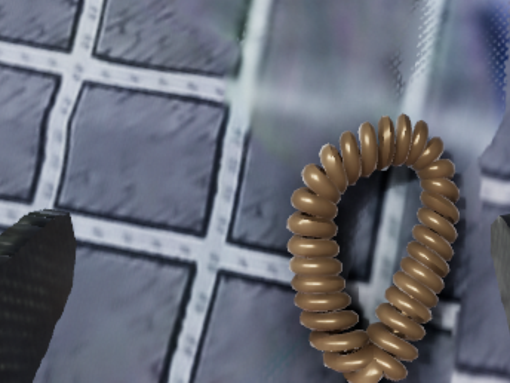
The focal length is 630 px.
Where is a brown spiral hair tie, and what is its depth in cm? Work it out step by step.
Location: (415, 153)
Edge pixels: (287, 247), (451, 247)
Apparent size = 451 − 287 = 164 px
Actual size ≈ 3.6 cm
Distance from the camera = focal length × actual size / apparent size = 630 × 3.6 / 164 = 13.8 cm
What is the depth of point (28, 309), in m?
0.07
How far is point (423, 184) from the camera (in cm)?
14.5
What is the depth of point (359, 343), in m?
0.14
